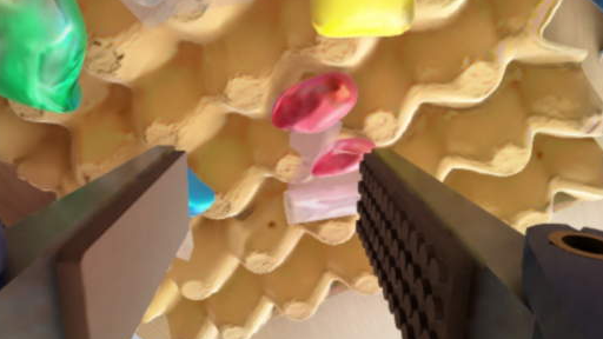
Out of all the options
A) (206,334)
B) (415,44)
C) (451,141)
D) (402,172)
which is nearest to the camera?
(402,172)

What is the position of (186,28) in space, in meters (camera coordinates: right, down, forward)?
(-0.055, -0.067, 0.196)

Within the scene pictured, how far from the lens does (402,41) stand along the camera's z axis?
233mm

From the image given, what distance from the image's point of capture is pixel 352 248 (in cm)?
27.5

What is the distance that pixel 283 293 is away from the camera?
0.284 metres

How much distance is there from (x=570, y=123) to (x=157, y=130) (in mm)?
211

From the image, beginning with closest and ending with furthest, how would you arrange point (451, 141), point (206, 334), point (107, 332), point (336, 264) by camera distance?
1. point (107, 332)
2. point (451, 141)
3. point (336, 264)
4. point (206, 334)

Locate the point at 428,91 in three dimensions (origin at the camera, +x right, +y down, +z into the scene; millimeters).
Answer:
(65, -41, 224)

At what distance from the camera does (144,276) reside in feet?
0.220

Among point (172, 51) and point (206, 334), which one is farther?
point (206, 334)

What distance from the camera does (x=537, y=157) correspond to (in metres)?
0.265

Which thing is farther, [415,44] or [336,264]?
[336,264]

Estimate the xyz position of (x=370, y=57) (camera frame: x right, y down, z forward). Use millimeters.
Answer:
(36, -59, 222)

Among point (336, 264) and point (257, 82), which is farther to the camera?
point (336, 264)

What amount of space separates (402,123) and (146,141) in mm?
132

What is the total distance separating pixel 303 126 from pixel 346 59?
3.8 centimetres

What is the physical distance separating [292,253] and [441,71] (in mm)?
152

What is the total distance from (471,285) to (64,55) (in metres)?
0.182

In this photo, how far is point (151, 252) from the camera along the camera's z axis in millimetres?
71

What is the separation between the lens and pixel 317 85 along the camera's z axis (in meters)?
0.204

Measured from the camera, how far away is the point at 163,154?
88 mm

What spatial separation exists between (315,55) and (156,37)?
82 mm

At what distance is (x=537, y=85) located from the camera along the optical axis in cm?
23.6
